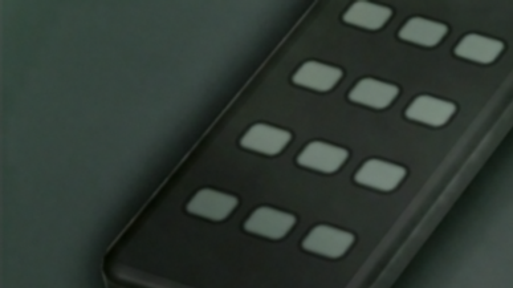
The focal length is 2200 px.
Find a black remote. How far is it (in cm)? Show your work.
Location: (347, 121)
Endpoints: (254, 73), (444, 217)
Size in pixels = √((444 - 254)² + (217 - 73)²) = 238 px
Physical size ≈ 4.3 cm
Distance from the camera = focal length × physical size / size in pixels = 2200 × 4.3 / 238 = 39.7 cm
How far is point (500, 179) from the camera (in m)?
0.41
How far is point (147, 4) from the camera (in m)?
0.42
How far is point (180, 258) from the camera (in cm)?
38.2
